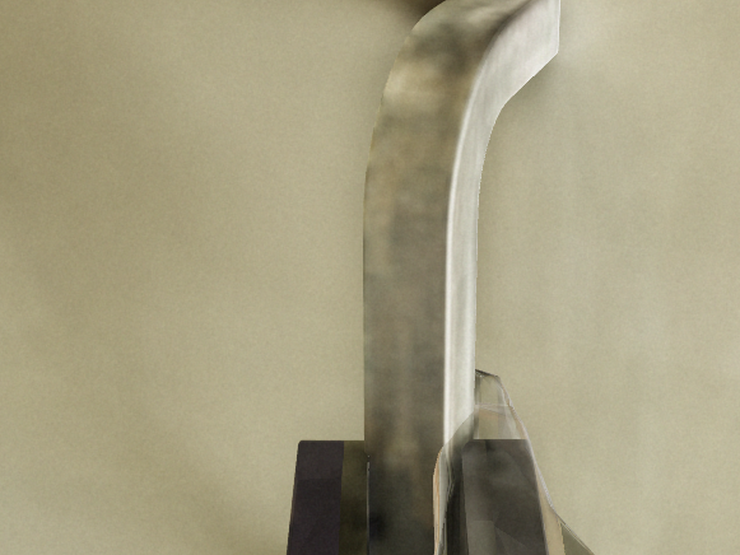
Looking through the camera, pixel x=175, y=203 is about 17.4 cm away.
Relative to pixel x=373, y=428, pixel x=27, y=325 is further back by 5.7 cm.
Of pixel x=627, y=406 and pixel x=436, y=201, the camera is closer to pixel x=436, y=201.
